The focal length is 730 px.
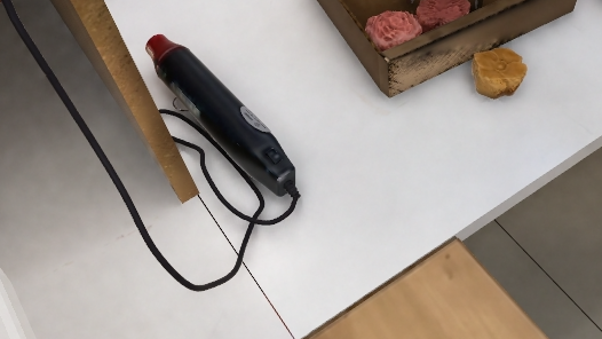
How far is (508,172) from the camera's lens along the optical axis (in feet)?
2.255

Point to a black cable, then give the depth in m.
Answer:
[164,263], 0.502 m

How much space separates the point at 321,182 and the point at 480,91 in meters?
0.187

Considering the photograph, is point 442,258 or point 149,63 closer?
point 442,258

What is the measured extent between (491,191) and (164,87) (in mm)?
365

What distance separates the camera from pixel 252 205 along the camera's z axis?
706 millimetres

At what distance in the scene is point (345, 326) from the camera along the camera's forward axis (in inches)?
24.86

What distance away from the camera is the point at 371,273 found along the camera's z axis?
2.138 ft

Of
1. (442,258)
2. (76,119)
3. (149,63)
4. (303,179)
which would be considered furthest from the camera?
(149,63)

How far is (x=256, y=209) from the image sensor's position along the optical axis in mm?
704

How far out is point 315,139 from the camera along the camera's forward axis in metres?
0.738

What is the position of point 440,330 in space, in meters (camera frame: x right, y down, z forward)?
(0.118, 0.136, 0.619)

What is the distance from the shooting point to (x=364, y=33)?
0.726 metres

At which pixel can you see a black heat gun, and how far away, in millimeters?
[174,60], 747 millimeters

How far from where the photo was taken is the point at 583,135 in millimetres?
698

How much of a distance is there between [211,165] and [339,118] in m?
0.138

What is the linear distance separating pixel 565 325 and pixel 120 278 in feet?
3.207

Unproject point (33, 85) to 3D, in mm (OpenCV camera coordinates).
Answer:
(-299, -94, 830)

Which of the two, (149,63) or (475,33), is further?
(149,63)
